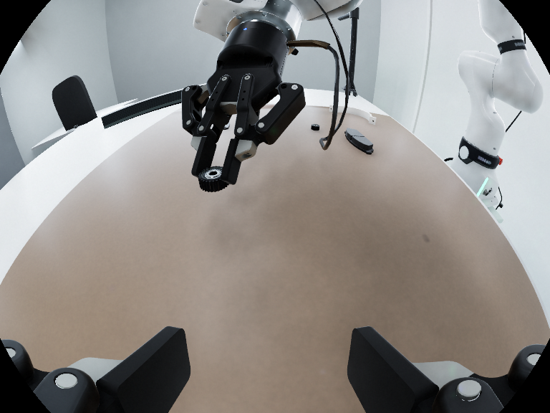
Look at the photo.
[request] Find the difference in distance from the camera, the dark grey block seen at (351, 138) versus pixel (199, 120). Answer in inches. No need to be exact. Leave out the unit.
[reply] 8
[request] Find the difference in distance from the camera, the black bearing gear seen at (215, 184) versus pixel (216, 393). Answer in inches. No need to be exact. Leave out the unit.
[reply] 3
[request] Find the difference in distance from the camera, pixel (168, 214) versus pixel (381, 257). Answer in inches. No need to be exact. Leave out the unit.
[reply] 2
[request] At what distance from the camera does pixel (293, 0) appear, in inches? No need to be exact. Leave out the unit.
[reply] 7
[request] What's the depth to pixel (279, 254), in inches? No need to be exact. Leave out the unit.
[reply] 8
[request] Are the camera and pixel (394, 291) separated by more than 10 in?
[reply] No.
